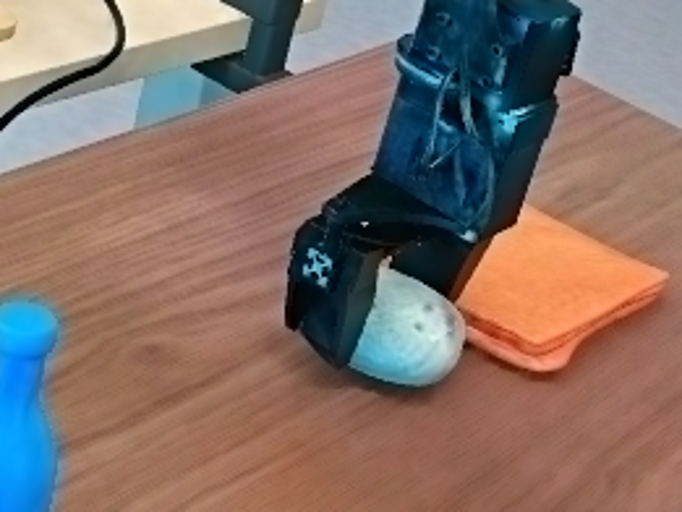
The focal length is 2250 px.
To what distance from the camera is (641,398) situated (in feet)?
2.73

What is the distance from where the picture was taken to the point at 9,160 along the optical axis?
2.41m

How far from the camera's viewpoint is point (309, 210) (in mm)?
903

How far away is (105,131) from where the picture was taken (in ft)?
8.28

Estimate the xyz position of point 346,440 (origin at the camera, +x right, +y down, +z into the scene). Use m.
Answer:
(0.002, 0.062, 0.760)

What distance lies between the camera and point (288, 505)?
0.72 meters

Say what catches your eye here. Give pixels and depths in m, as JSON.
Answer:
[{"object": "potato like stone", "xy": [406, 338], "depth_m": 0.774}]

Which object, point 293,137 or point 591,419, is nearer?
point 591,419

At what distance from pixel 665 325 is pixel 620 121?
0.19m

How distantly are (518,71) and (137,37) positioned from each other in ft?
1.11

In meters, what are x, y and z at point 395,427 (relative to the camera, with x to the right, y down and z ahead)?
(0.019, 0.059, 0.775)

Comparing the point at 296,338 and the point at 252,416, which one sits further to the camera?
the point at 296,338

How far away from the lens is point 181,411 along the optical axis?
75.2 cm

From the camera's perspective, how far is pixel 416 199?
759 millimetres

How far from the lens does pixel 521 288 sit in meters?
0.86

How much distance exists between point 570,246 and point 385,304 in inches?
5.74
